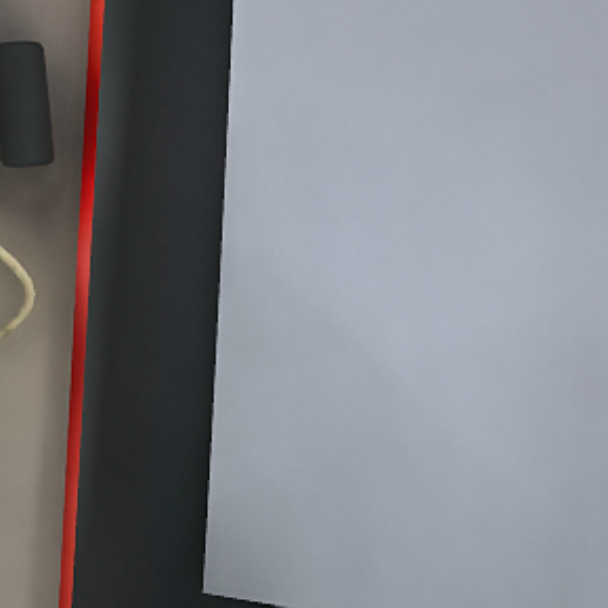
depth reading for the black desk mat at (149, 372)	25 centimeters
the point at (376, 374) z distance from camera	24 centimeters
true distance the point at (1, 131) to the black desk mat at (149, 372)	5 centimeters
